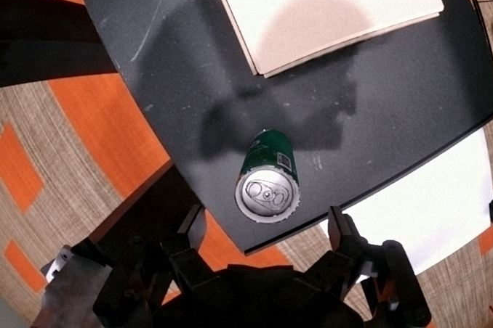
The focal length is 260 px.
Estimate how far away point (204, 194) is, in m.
0.35
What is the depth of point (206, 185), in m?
0.34
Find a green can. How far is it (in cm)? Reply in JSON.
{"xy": [269, 156], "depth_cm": 21.4}
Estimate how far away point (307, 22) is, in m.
0.19
